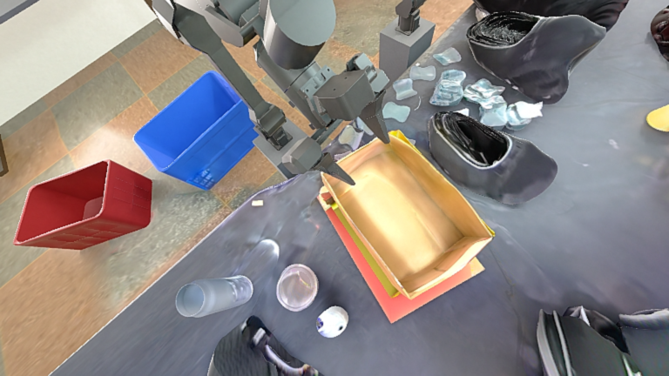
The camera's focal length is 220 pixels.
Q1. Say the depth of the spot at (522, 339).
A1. Estimated at 434 millimeters.

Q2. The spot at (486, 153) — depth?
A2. Somewhere near 557 millimeters.

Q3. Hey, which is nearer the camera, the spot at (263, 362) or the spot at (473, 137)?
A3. The closer one is the spot at (263, 362).

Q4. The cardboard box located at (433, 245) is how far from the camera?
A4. The depth is 479 millimeters.

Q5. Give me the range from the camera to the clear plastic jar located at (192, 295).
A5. The clear plastic jar located at (192, 295) sits about 452 millimeters away.

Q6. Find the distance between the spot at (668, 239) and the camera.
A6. The spot at (668, 239) sits about 460 millimeters away.

